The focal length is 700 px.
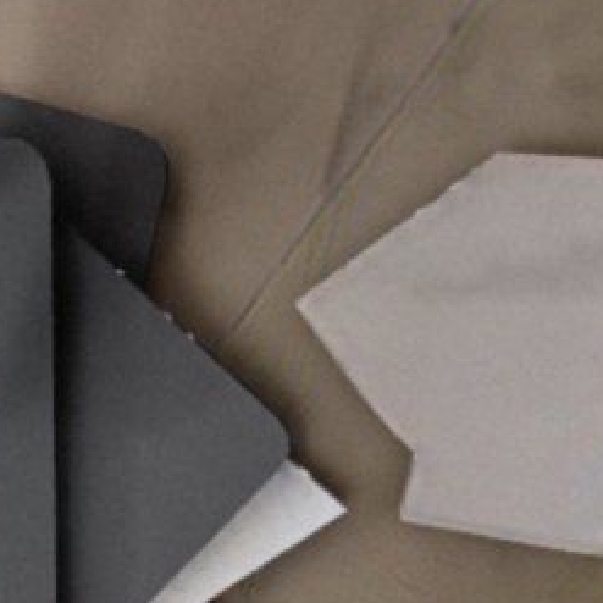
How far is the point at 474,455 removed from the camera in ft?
0.64

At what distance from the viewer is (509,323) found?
0.19 metres

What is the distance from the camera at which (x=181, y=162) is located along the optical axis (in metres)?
0.21

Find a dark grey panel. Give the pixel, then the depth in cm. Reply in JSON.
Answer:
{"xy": [142, 501], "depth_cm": 20.7}

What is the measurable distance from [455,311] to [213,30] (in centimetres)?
10.0

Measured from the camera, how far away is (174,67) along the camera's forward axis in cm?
20.3

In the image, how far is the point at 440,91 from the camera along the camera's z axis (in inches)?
7.60

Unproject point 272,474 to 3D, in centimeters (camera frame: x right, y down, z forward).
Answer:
(-0.8, 5.0, 19.8)

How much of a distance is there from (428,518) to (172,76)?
0.14 m

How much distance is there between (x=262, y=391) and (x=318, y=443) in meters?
0.02

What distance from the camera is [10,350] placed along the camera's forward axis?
0.665ft

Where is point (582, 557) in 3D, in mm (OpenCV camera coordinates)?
(80, 74, 200)

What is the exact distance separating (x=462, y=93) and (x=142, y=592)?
171 mm

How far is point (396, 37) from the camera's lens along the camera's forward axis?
19.3 centimetres

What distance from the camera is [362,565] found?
0.21 m
